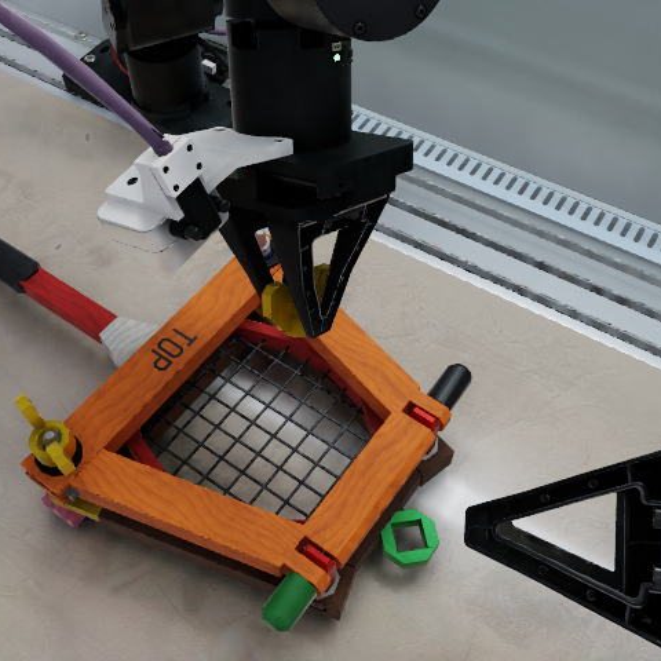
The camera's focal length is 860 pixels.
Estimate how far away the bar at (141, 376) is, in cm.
51.3
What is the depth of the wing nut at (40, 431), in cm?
45.3
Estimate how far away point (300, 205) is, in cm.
38.5
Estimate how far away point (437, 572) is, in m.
0.497
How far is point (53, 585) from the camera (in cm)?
49.7
